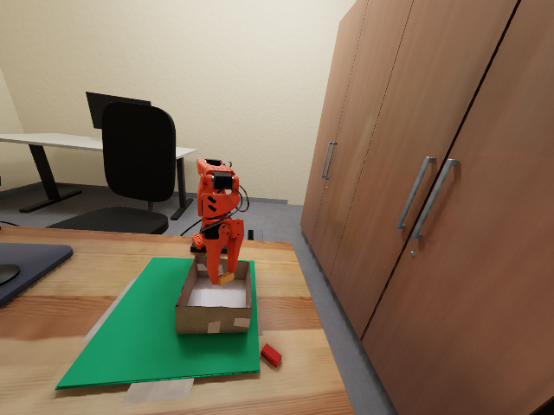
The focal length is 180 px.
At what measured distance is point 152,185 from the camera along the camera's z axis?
3.676 ft

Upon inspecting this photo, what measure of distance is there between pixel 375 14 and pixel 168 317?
5.513ft

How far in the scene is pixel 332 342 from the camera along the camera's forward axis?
1040 millimetres

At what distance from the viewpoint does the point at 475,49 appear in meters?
0.559

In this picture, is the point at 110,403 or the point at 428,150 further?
the point at 428,150

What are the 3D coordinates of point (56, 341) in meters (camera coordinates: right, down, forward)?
(-0.329, 0.200, 0.272)

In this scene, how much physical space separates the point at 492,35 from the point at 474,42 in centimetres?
4.6

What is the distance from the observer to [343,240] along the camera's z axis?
4.024ft

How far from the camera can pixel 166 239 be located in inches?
21.38

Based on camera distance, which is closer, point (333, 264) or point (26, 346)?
point (26, 346)

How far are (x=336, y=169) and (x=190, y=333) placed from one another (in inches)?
52.71

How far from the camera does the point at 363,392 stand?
847 mm

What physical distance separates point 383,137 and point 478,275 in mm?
680

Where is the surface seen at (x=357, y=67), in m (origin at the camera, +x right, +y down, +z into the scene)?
(0.530, -0.920, 1.190)

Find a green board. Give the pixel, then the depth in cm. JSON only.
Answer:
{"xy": [131, 353], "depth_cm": 26.4}

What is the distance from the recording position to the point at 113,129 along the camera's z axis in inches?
42.34

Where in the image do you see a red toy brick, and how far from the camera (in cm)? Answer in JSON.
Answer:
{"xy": [269, 357], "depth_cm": 28.6}

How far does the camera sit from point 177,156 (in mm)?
1805

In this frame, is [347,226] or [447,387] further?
[347,226]
